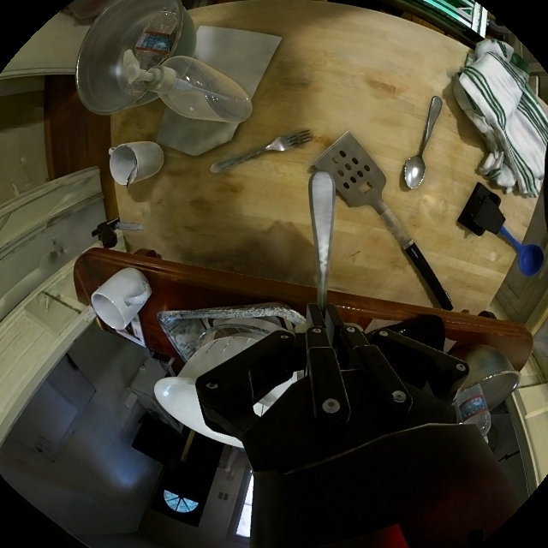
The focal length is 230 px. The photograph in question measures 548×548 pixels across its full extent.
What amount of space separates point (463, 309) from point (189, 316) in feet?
2.181

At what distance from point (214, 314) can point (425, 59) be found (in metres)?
0.582

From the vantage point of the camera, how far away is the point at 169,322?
378mm

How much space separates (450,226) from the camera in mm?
389

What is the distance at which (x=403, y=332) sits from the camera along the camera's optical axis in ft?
1.143

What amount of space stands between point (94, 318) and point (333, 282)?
0.651 m

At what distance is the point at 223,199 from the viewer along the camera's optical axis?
458 mm

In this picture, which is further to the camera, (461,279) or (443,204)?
(461,279)

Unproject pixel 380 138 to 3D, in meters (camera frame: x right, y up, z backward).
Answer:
(0.190, 0.242, -0.338)

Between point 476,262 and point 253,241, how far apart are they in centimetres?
53.9

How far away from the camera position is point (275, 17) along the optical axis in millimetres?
236

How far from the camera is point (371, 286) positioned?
50.5cm

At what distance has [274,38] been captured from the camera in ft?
0.858

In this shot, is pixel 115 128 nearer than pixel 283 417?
No

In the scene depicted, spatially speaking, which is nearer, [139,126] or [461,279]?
[139,126]

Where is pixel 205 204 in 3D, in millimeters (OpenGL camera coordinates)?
(-147, 149, -470)

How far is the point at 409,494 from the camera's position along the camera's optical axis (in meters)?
0.022
